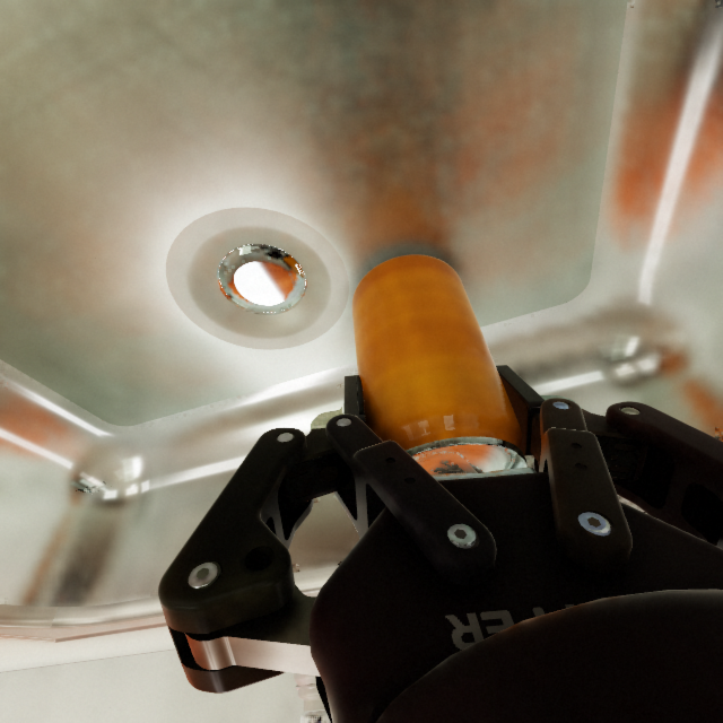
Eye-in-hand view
what is distance between the surface at (585, 141) and the surface at (424, 545)
A rough figure will do.
Answer: Somewhere around 0.16 m.
Estimate the camera's range to the surface at (219, 722). A rough figure will do.
Answer: 0.32 m from the camera.
How far is the surface at (236, 332) from where the picture was taken? A rough figure will do.
Answer: Roughly 0.22 m.
Checking: how far is the surface at (388, 449) from the surface at (236, 332)? A rough figure will do.
Answer: Close to 0.15 m.
Depth check: is the surface at (585, 141) in front of the surface at (0, 359) from the camera's point of view?
Answer: yes
i need the depth for the surface at (263, 262)
A rough figure will do.
Answer: Maybe 0.19 m.
